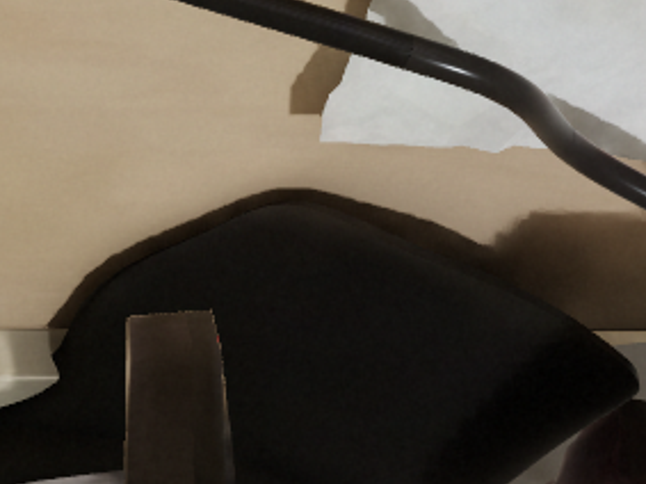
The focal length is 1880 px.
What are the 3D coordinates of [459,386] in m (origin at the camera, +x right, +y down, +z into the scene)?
(0.035, 0.037, 0.485)

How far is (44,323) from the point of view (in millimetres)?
492

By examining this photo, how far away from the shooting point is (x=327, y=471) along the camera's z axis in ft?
1.620

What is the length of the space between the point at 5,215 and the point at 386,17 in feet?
0.361

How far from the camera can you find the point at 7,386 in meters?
0.485

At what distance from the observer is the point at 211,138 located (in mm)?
430

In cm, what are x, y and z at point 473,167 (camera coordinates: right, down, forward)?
(3.7, -1.8, 46.5)

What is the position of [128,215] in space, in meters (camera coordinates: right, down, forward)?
(-0.047, -0.006, 0.453)

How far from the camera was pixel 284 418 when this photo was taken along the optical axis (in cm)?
48.3

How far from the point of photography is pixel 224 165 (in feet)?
1.449

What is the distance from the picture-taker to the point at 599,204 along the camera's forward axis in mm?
494

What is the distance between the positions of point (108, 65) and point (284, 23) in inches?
3.64

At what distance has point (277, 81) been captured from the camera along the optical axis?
415mm

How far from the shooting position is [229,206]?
459 mm
